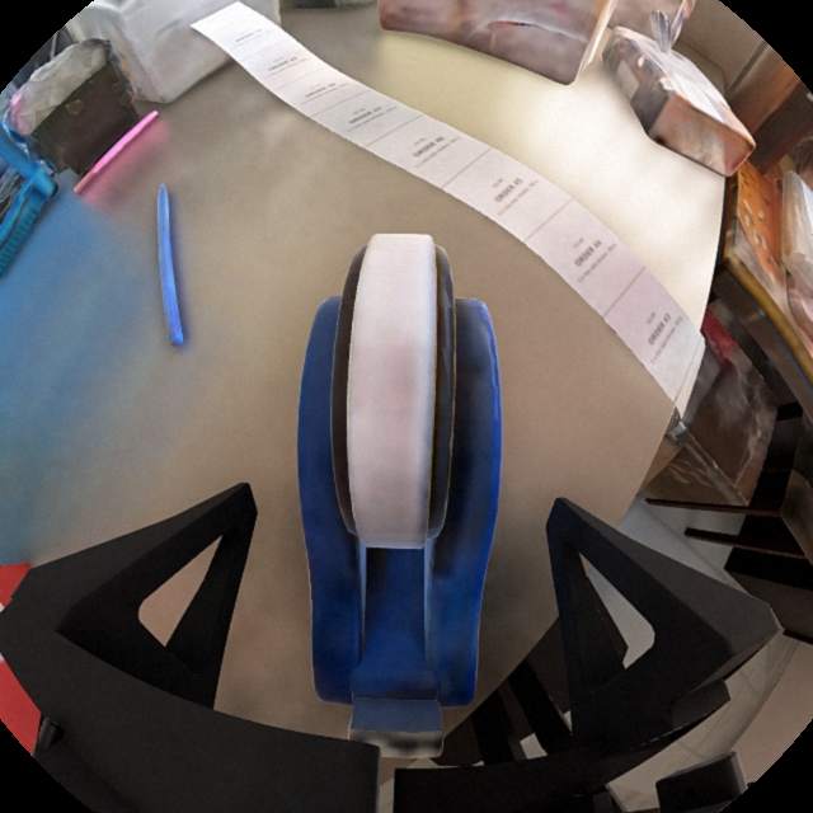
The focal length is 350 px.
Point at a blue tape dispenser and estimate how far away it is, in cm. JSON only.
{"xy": [399, 642], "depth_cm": 10.0}
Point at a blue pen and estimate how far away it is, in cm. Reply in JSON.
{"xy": [165, 244], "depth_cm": 16.5}
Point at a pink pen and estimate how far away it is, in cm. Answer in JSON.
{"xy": [87, 179], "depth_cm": 18.4}
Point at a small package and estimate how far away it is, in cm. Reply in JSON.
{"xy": [667, 117], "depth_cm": 16.2}
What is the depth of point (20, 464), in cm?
14.8
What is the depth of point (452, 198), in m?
0.174
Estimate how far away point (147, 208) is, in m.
0.179
